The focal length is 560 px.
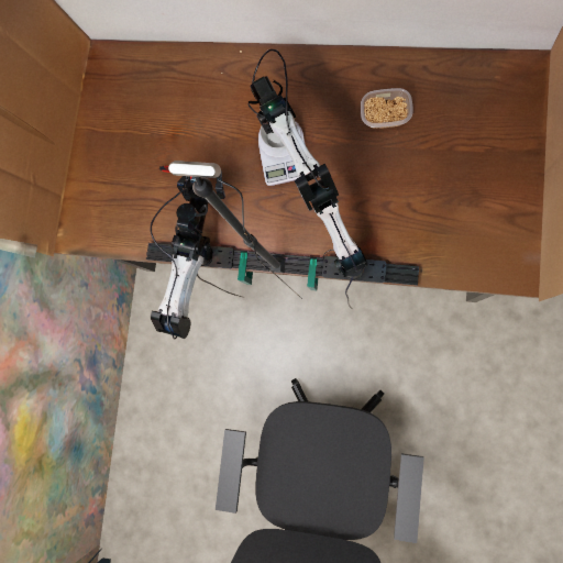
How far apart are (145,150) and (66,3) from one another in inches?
20.63

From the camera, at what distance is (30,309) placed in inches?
74.17

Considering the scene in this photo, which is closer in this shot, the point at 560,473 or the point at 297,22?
the point at 297,22

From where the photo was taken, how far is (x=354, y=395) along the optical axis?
97.62 inches

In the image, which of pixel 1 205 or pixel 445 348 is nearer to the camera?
pixel 1 205

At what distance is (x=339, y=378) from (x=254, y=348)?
0.412 m

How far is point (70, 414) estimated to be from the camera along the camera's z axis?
2.210m

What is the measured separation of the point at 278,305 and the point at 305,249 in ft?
2.553

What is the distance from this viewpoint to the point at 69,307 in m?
2.132

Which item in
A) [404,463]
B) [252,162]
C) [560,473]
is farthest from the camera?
[560,473]

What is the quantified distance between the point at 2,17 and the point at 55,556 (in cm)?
194.3

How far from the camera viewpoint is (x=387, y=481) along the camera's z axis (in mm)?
1960

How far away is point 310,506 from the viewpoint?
6.526 ft

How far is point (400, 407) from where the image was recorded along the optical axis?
2444mm

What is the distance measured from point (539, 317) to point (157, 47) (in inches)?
74.64

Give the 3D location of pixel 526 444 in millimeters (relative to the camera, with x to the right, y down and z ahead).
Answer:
(1036, 691, 2350)

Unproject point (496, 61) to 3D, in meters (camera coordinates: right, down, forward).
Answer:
(0.703, -0.721, 1.815)

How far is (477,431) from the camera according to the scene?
2.385 meters

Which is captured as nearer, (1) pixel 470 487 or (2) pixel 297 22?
(2) pixel 297 22

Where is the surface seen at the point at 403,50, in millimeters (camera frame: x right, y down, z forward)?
(408, -778, 1866)

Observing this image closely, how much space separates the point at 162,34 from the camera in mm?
1963

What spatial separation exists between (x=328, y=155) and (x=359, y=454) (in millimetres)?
1056

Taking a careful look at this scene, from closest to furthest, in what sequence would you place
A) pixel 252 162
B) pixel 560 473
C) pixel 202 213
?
pixel 202 213 < pixel 252 162 < pixel 560 473
